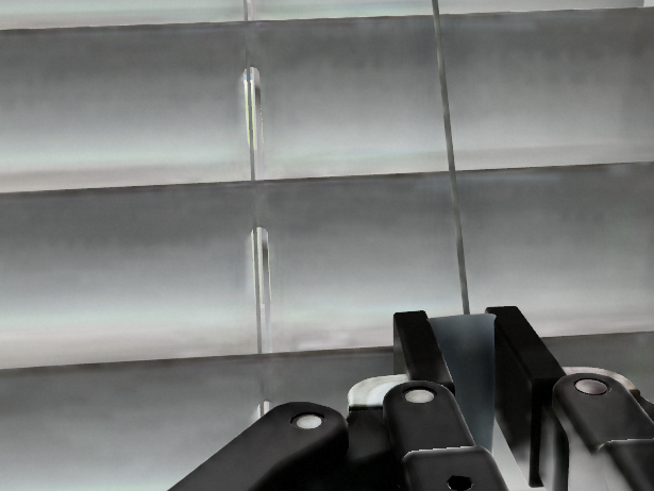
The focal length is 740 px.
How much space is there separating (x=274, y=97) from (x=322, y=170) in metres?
0.02

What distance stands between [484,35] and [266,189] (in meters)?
0.07

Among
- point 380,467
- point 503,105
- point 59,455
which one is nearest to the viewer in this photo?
point 380,467

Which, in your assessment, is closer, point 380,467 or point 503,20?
point 380,467

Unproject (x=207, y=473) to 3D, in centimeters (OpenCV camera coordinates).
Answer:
(-1.6, 3.1, 10.2)

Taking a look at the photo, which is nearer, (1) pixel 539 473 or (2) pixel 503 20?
(1) pixel 539 473

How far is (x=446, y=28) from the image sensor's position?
0.20 m

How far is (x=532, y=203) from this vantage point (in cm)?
19.1

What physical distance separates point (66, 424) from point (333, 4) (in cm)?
13.3

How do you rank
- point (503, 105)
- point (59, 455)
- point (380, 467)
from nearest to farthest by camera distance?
point (380, 467) < point (59, 455) < point (503, 105)

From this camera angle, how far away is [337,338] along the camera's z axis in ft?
0.65

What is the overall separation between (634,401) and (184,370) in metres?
0.10

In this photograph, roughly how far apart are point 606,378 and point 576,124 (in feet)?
0.34

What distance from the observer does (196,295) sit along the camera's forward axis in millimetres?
192

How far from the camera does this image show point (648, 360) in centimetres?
18.4

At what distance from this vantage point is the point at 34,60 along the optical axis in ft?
0.63

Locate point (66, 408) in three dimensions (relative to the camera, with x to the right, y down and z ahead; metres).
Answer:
(-0.062, 0.039, 0.178)

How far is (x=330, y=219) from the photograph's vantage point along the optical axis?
0.19 metres

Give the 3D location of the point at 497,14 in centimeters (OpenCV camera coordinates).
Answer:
(4.5, -6.1, 19.6)

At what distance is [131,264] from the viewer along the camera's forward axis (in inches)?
7.41

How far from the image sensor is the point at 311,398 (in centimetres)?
18.1

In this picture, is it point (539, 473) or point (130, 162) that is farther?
point (130, 162)

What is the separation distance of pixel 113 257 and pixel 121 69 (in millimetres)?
49
